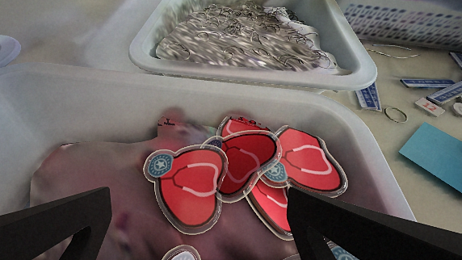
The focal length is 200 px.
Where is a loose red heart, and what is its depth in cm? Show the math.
Location: (191, 182)
Opposite edges: (183, 147), (195, 234)
Span in pixels = √((195 − 183)² + (234 − 147)²) = 88 px
Real span ≈ 5.3 cm
Depth = focal length × real span / span in pixels = 200 × 5.3 / 88 = 12.0 cm
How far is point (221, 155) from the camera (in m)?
0.145
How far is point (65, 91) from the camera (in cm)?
18.8
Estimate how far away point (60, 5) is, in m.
0.502
